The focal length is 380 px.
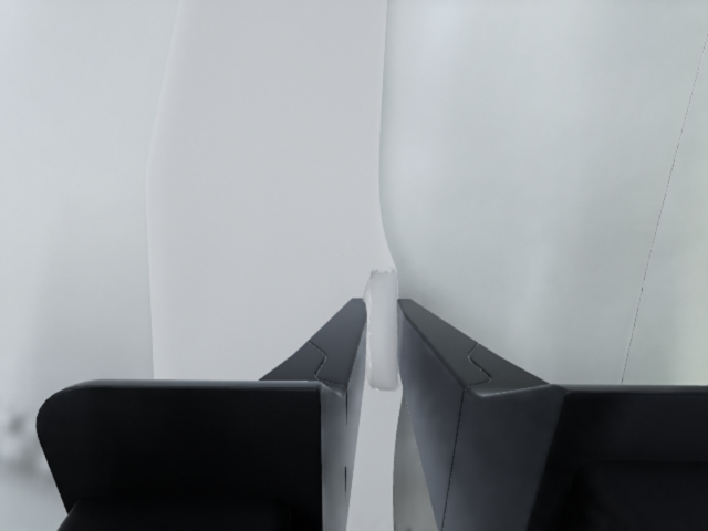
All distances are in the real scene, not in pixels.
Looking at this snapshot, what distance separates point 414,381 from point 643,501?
2.13 inches

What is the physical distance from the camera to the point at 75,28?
0.416 feet

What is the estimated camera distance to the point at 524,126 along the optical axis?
0.12 metres

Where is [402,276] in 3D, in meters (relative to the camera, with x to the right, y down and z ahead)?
(0.015, 0.003, 0.120)

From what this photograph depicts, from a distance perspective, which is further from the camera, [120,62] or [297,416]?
[120,62]

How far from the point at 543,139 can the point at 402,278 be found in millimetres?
65

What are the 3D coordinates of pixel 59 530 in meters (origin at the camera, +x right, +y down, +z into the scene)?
(-0.030, 0.027, 0.039)

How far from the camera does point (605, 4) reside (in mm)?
129

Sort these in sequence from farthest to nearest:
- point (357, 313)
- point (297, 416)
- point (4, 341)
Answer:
1. point (4, 341)
2. point (357, 313)
3. point (297, 416)

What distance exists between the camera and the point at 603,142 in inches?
4.90

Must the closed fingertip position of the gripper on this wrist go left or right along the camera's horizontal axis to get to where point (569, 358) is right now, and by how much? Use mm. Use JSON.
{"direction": "right", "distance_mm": 60}

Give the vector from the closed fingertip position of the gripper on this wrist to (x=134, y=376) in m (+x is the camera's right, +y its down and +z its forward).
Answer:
(-0.074, 0.019, 0.004)

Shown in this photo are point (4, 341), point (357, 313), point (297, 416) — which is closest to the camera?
point (297, 416)

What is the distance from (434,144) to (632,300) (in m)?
0.08

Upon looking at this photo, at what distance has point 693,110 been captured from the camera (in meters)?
0.12

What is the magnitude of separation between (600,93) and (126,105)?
6.15 inches

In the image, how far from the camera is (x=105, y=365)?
0.384 feet

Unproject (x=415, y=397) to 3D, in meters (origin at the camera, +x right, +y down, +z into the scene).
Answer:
(0.014, 0.031, 0.088)

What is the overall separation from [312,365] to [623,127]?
12.9 centimetres

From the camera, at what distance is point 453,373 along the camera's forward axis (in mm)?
65

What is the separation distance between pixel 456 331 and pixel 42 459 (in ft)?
0.42

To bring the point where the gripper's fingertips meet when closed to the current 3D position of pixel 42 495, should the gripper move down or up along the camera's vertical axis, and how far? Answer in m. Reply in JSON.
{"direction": "down", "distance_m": 0.054}

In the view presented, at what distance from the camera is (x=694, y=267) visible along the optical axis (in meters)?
0.12

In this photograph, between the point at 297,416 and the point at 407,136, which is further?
the point at 407,136

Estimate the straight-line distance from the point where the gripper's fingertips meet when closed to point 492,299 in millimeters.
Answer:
38

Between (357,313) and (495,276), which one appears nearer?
(357,313)

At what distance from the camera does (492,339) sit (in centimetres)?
11.9
